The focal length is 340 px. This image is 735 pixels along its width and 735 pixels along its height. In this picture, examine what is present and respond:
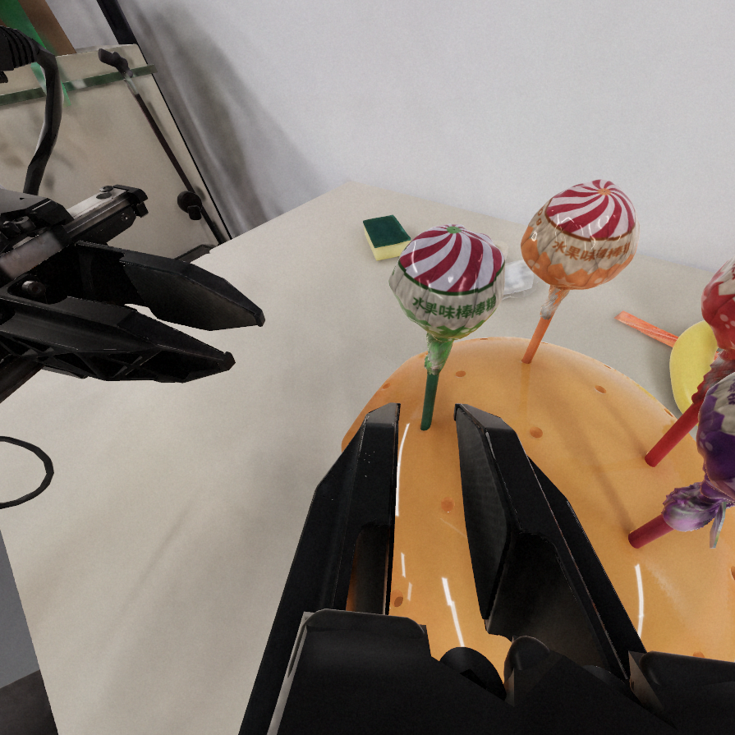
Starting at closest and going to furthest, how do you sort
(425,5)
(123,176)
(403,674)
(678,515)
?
(403,674), (678,515), (425,5), (123,176)

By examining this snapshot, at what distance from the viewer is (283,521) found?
0.34 metres

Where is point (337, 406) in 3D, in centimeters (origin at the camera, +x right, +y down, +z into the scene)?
(-3.1, 4.6, 41.3)

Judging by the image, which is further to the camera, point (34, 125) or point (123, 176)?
point (123, 176)

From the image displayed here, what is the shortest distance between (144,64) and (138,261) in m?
1.10

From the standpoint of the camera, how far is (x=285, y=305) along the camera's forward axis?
1.823 feet

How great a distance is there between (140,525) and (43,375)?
0.33 meters

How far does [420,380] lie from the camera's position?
0.15 m

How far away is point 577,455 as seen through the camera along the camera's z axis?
0.348 feet

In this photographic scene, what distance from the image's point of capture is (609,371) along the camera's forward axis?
0.14 meters

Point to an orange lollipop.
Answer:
[604, 236]

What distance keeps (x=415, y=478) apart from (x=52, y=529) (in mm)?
435

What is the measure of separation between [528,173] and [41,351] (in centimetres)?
66.7

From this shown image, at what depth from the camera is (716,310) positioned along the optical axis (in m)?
0.06

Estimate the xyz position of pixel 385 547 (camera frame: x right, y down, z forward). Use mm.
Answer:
(4, 28, 54)

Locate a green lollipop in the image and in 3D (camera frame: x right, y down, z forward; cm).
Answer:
[424, 282], at (1.3, -1.8, 7.0)

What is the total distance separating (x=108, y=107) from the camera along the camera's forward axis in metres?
0.84

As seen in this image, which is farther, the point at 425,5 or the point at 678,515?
the point at 425,5

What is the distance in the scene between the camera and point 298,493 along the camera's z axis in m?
0.35
